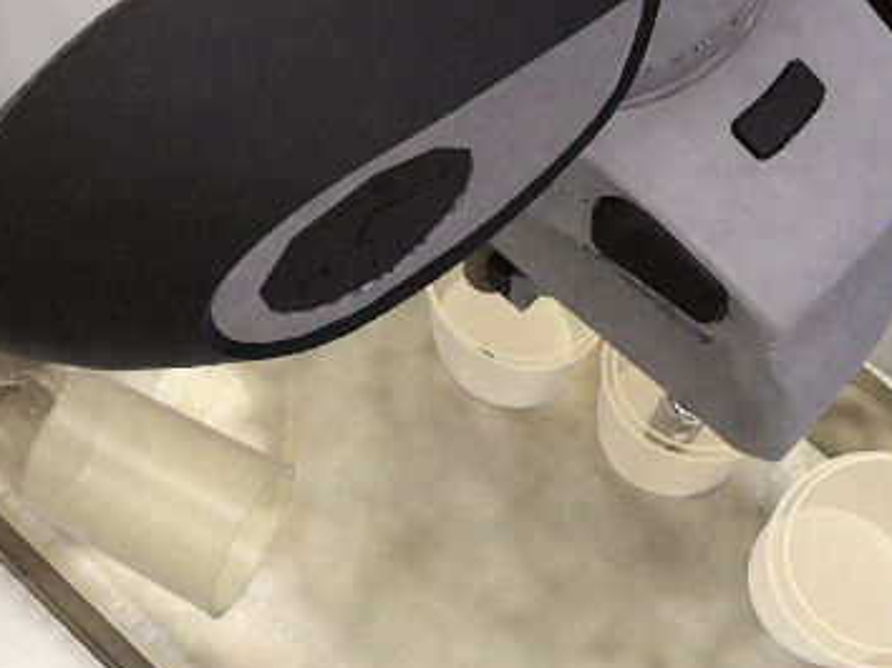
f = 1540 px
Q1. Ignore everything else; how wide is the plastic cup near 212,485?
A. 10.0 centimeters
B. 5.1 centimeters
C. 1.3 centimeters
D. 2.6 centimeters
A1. B. 5.1 centimeters

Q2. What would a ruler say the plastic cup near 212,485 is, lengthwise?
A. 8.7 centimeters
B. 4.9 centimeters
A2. A. 8.7 centimeters

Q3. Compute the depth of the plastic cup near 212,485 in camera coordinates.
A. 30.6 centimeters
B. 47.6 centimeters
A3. B. 47.6 centimeters

